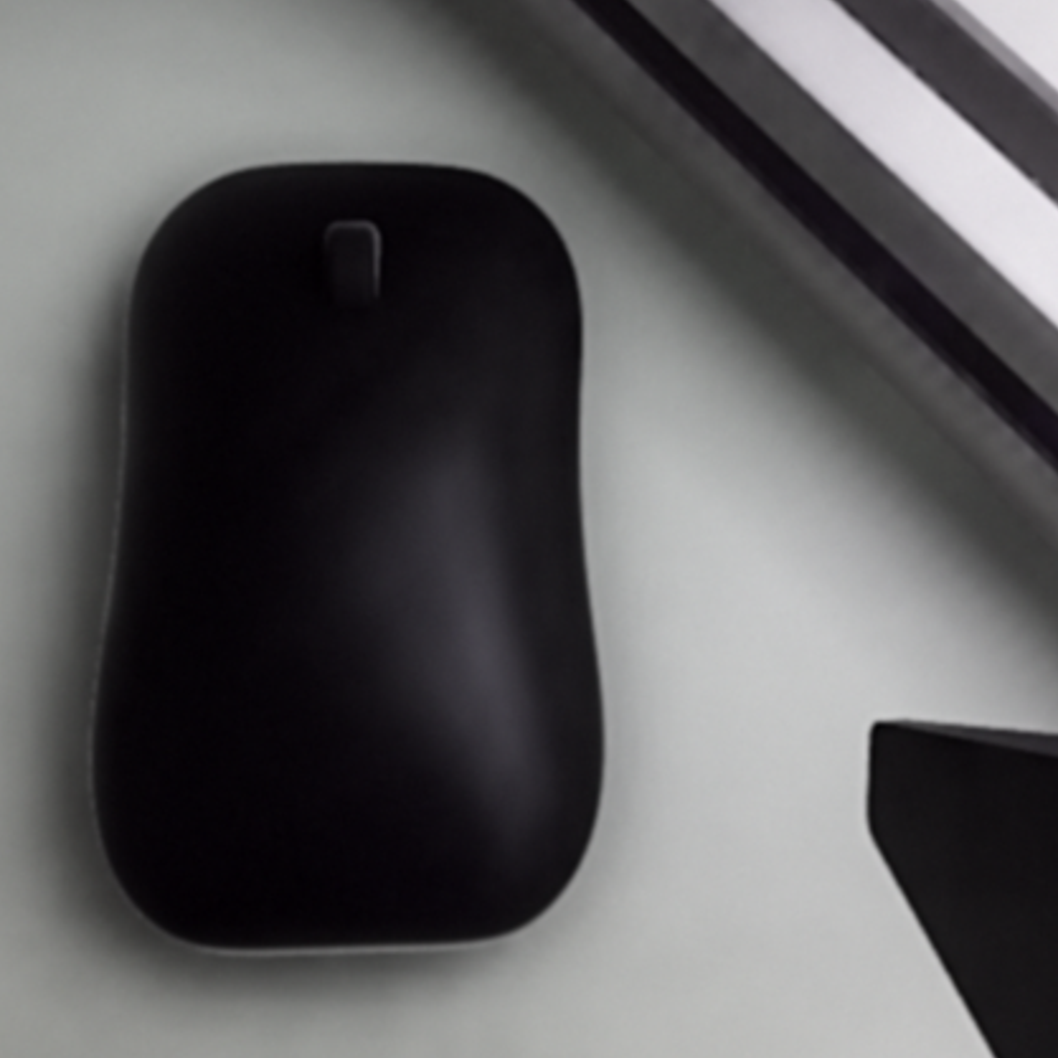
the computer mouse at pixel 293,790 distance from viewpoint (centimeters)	16
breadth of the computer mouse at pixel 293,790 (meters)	0.06
